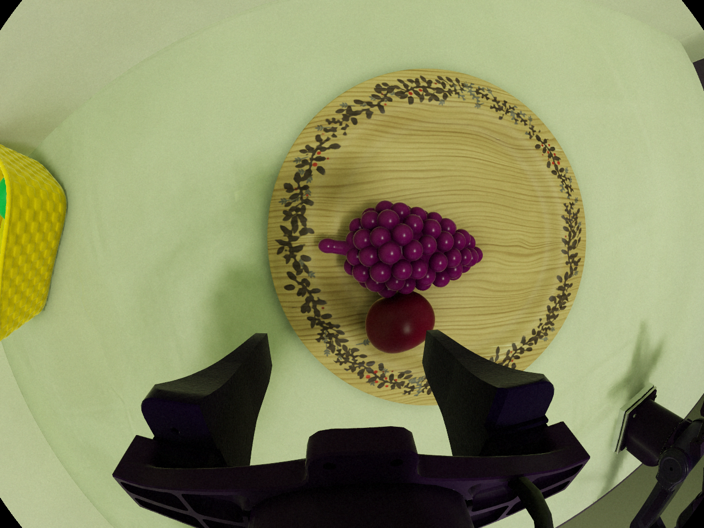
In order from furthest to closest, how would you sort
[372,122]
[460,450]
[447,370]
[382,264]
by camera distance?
[372,122] → [382,264] → [447,370] → [460,450]

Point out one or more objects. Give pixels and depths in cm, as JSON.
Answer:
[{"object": "purple grapes", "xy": [416, 257], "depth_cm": 18.2}]

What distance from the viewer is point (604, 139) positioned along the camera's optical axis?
0.236 metres

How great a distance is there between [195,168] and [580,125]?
1.349ft

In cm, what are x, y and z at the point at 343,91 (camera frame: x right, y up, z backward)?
(-0.8, 15.3, -22.7)

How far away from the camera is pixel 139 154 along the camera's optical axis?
22.6cm

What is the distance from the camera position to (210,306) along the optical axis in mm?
244

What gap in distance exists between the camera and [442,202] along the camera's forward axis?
236 millimetres

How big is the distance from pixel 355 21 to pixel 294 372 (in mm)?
347

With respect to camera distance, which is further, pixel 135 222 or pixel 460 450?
pixel 135 222

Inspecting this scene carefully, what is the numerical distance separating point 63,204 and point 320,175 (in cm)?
31.4

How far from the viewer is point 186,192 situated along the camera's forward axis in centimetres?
23.2

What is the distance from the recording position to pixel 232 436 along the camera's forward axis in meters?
0.082

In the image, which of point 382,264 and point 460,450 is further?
point 382,264

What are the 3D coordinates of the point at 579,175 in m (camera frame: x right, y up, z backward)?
(0.250, 0.097, -0.241)

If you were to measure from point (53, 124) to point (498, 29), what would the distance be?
0.560 meters

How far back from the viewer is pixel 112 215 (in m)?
0.231

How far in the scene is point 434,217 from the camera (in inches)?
7.78
